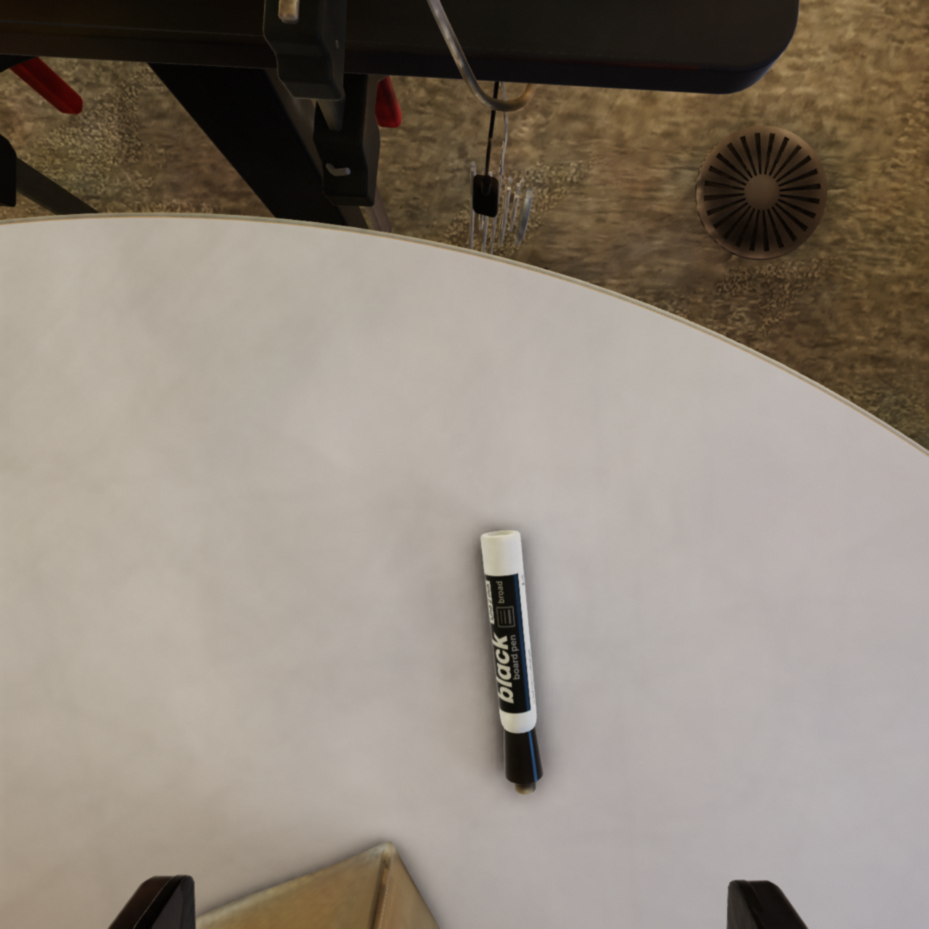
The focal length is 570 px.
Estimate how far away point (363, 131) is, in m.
0.278
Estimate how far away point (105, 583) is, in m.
0.278
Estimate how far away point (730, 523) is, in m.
0.276
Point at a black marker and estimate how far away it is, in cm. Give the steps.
Pixel: (515, 622)
Edge pixels: (500, 530), (518, 732)
Apparent span = sqrt((518 - 500)**2 + (732 - 530)**2) = 203 px
Actual span ~ 9.3 cm
Depth = focal length * actual span / apparent span = 570 * 9.3 / 203 = 26.1 cm
